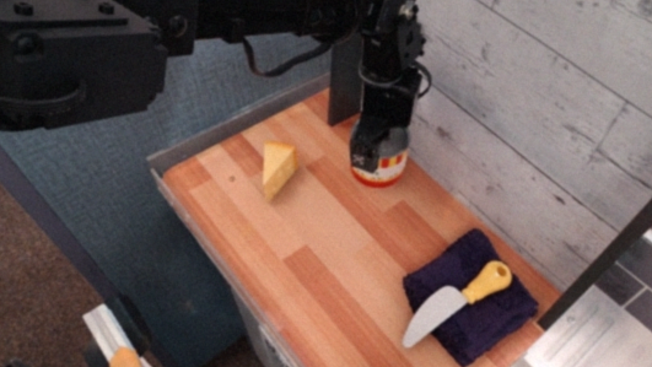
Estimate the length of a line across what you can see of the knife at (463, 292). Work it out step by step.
Physical size ≈ 11.7 cm
Edges: (406, 329), (506, 266)
Size in the image = √((506 - 406)² + (329 - 266)²) = 118 px
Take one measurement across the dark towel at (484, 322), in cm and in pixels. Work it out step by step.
Physical size ≈ 10.1 cm
Edges: (447, 351), (528, 290)
Size in the image = √((528 - 447)² + (351 - 290)²) = 101 px
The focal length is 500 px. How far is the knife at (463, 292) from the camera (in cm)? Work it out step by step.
Distance = focal length × physical size / size in the image = 500 × 11.7 / 118 = 49.6 cm
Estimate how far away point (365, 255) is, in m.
0.512
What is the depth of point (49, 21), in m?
0.138
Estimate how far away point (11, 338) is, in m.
0.950
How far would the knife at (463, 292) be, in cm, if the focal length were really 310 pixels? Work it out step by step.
Distance = focal length × physical size / size in the image = 310 × 11.7 / 118 = 30.7 cm
